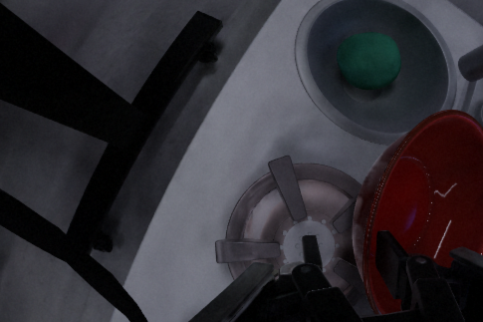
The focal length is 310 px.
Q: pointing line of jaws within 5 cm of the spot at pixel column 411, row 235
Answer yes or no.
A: no
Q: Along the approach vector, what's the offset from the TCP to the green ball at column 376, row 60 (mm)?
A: 134 mm
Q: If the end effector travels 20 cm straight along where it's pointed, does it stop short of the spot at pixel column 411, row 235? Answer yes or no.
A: no
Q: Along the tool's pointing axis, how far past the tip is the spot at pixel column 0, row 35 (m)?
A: 0.056 m
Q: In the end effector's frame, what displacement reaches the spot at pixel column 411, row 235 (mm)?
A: right 76 mm, then down 27 mm, then forward 80 mm
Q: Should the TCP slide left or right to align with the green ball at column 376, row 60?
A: right
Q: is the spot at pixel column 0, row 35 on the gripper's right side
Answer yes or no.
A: no
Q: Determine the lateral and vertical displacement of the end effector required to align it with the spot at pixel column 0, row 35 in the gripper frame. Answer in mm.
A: left 297 mm, then up 173 mm
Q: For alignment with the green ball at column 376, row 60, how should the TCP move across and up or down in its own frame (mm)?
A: right 52 mm, then up 126 mm
